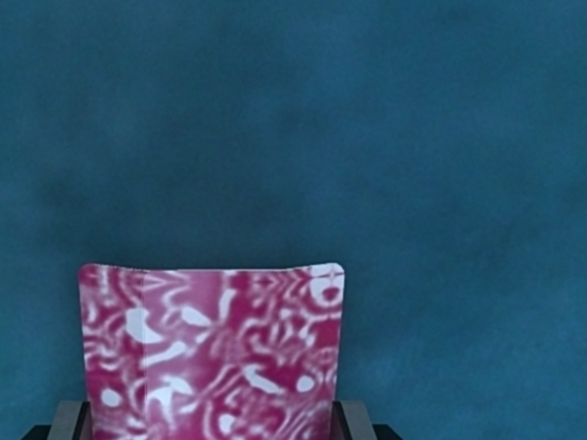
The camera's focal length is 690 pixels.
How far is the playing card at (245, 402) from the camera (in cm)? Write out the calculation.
Actual size: about 5.4 cm
Edge pixels: (90, 402), (332, 402)
Apparent size = 332 - 90 = 242 px
Distance from the camera = focal length * actual size / apparent size = 690 * 5.4 / 242 = 15.4 cm
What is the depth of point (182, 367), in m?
0.145
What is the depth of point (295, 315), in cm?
14.2
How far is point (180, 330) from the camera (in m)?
0.142
